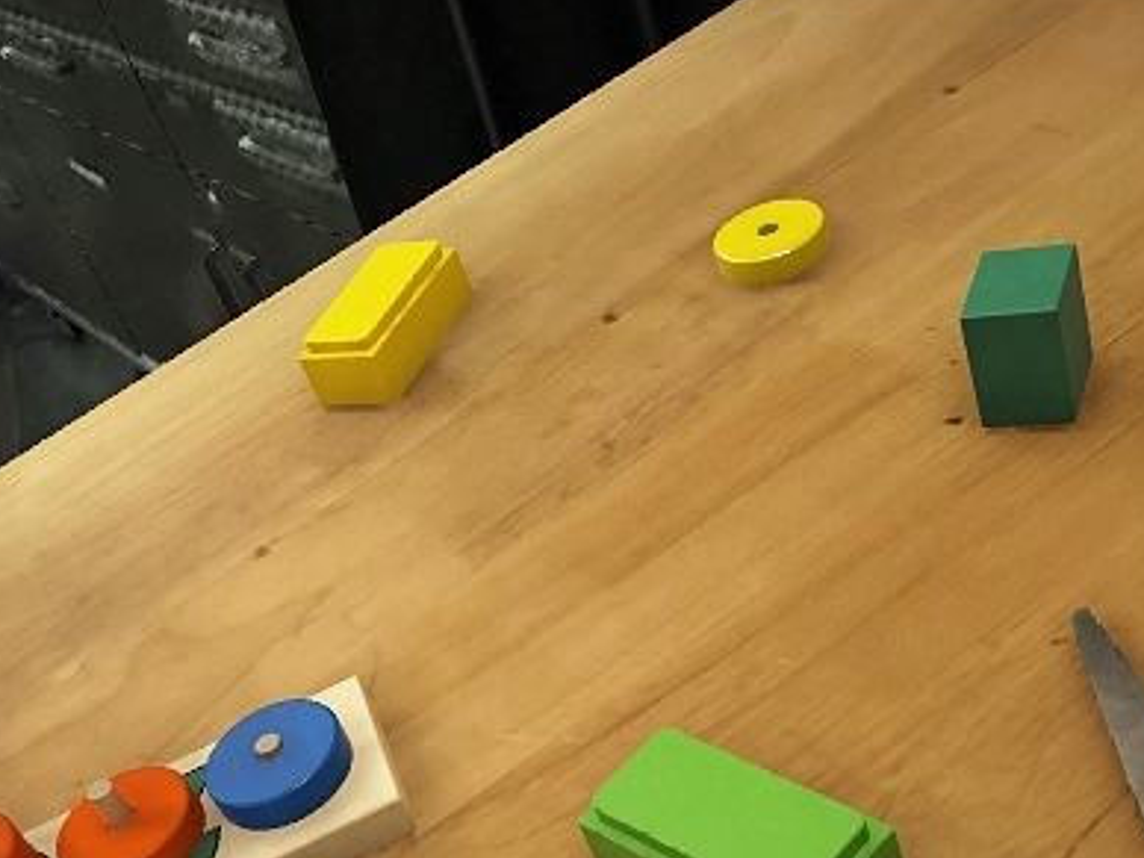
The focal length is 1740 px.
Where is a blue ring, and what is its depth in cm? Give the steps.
Position in the image: (257, 794)
Opposite edges: (218, 805), (341, 723)
Size in the image = sqrt((341 - 218)^2 + (805 - 723)^2) = 148 px
Physical size ≈ 3.6 cm
Distance from the camera = focal length * physical size / size in the image = 1740 * 3.6 / 148 = 42.3 cm
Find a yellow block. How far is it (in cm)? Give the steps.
Position in the image: (387, 305)
Opposite edges: (325, 403), (442, 248)
Size in the image = sqrt((442 - 325)^2 + (403 - 248)^2) = 194 px
Physical size ≈ 6.8 cm
Distance from the camera = focal length * physical size / size in the image = 1740 * 6.8 / 194 = 61.0 cm
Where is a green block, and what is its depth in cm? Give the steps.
Position in the image: (1045, 381)
Opposite edges: (1017, 247), (1034, 423)
Size in the image = sqrt((1034 - 1017)^2 + (423 - 247)^2) = 177 px
Physical size ≈ 4.6 cm
Distance from the camera = focal length * physical size / size in the image = 1740 * 4.6 / 177 = 45.2 cm
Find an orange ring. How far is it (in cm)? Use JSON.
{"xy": [92, 856], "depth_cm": 42.3}
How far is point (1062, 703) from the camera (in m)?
0.387
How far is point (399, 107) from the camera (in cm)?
82.2
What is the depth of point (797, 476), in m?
0.479
